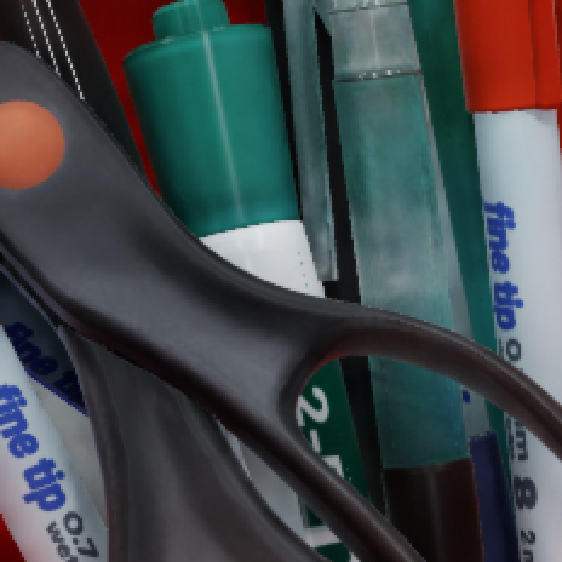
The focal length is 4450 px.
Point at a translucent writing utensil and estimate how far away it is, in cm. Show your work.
Location: (362, 56)
Endpoints: (298, 173), (430, 156)
Span in pixels = √((430 − 298)² + (173 − 156)²) = 133 px
Physical span ≈ 1.6 cm
Depth = focal length × physical span / span in pixels = 4450 × 1.6 / 133 = 53.5 cm
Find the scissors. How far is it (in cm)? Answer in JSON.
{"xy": [158, 388], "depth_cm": 50.8}
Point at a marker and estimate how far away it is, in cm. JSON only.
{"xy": [507, 148], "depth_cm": 53.3}
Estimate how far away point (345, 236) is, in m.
0.540
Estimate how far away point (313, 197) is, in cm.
53.4
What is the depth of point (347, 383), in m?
0.541
